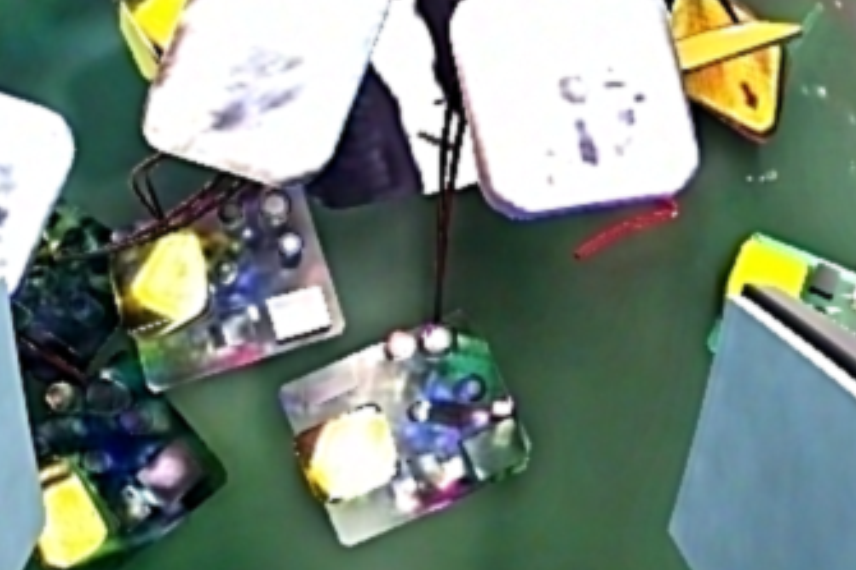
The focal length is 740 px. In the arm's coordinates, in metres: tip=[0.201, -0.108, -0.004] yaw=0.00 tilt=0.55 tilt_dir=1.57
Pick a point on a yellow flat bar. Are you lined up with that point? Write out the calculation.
Yellow flat bar: pixel (739, 31)
Spot straight below the gripper: (347, 439)
Gap right in the image ≈ 0.089 m
Gap up in the image ≈ 0.093 m
Image right, in the arm's axes = (cos(yaw), sin(yaw)) = (cos(0.00), sin(0.00)) = (1.000, 0.000)
Image up, in the arm's axes = (-sin(yaw), cos(yaw)) = (0.000, 1.000)
Move = gap right · image right + gap up · image up = 0.089 · (1.000, 0.000) + 0.093 · (0.000, 1.000) = (0.089, 0.093) m
Goal = tip + move = (0.201, -0.108) + (0.089, 0.093) = (0.290, -0.015) m
Length of the move = √(0.089² + 0.093²) = 0.129 m
Lined up (within 0.02 m)? 0.129 ≥ 0.02, so no
